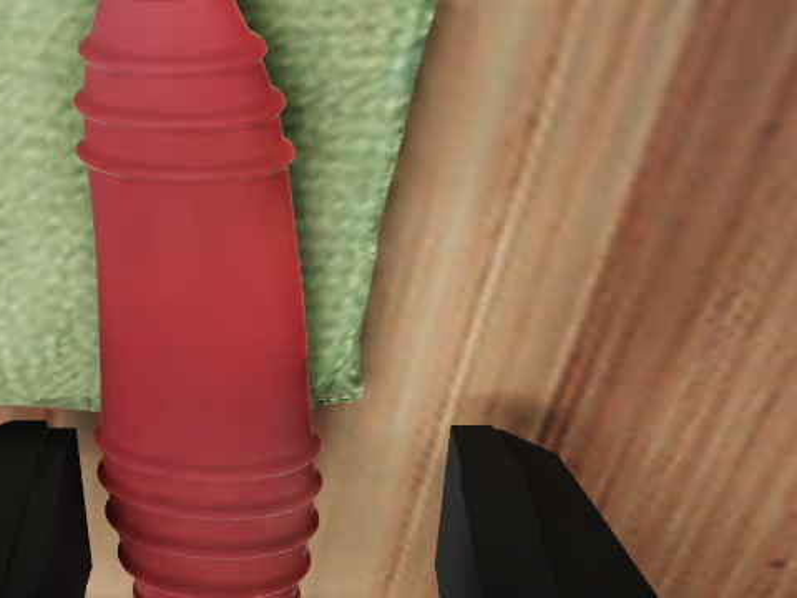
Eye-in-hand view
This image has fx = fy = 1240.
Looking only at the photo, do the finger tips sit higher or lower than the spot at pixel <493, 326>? lower
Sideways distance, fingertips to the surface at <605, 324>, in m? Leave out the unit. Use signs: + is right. 0.040
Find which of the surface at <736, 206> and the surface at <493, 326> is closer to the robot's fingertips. surface at <493, 326>
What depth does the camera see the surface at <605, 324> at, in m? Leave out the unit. 0.144
